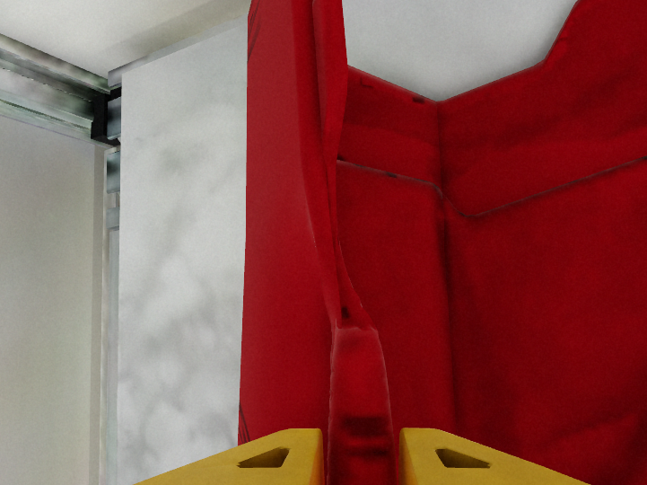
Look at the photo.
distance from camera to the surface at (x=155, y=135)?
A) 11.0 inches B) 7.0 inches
A)
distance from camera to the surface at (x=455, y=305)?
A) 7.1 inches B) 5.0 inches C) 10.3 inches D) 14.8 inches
A)
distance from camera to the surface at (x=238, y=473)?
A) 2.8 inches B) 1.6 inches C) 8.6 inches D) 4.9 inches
A)
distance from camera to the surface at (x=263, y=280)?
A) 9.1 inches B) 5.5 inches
B)
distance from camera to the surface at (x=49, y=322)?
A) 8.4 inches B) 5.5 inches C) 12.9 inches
C)
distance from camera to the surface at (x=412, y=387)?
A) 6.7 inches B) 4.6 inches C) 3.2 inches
A)
